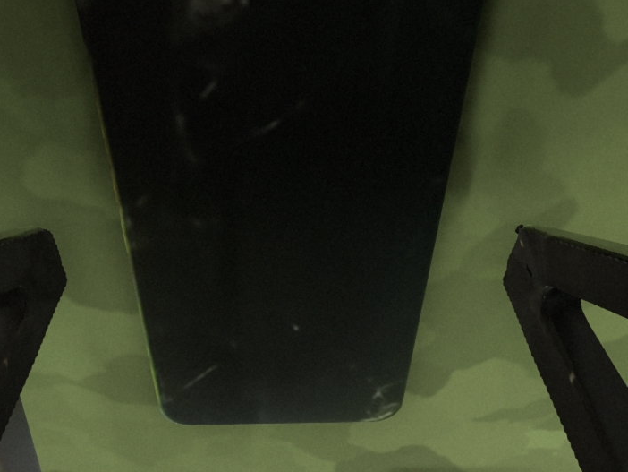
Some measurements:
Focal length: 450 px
horizontal and vertical end effector correction for point 520,447 = Right: 8.1cm; down: 9.4cm.
point 491,204 side relative to gripper (left/right) = Right.
point 5,22 lateral displacement relative to the gripper = Left: 5.4cm.
tool tip to point 491,204 along axis = 2.1cm.
Wrist image vertical direction from the gripper axis for point 5,22 = Up.
